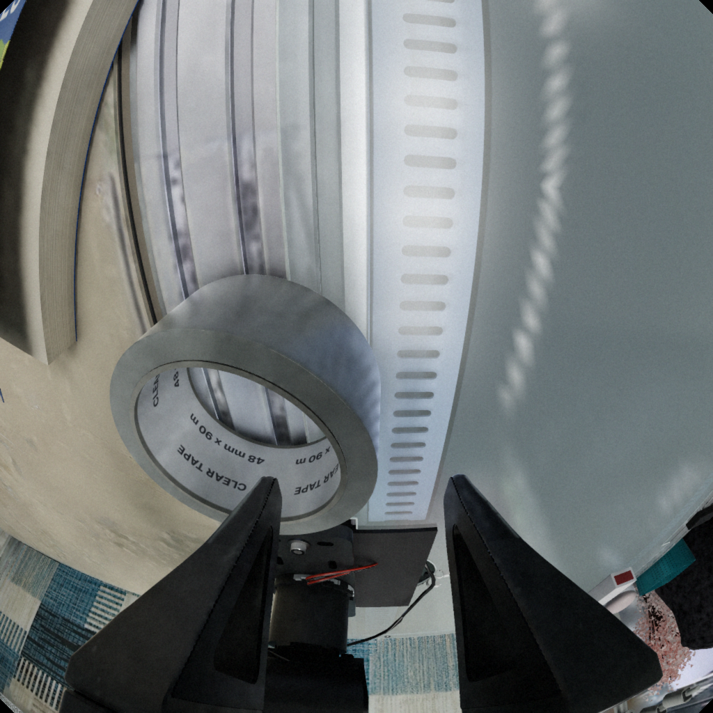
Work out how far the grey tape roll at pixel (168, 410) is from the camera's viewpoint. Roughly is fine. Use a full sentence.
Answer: The distance from the camera to the grey tape roll at pixel (168, 410) is 13 cm.
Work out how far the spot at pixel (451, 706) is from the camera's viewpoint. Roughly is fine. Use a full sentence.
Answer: The distance from the camera to the spot at pixel (451, 706) is 31 cm.
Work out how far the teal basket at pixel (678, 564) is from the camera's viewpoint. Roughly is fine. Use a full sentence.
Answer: The distance from the camera to the teal basket at pixel (678, 564) is 32 cm.
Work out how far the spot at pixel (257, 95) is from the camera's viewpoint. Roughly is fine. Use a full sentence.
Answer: The distance from the camera to the spot at pixel (257, 95) is 9 cm.
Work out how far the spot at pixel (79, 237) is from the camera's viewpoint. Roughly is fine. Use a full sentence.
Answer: The distance from the camera to the spot at pixel (79, 237) is 11 cm.
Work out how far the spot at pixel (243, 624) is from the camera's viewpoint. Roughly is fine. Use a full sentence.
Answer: The distance from the camera to the spot at pixel (243, 624) is 7 cm.
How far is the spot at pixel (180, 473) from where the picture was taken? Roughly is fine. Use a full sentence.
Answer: The camera sees the spot at pixel (180, 473) at a depth of 12 cm.
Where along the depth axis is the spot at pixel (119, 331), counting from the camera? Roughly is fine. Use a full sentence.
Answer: In camera coordinates, the spot at pixel (119, 331) has a depth of 13 cm.
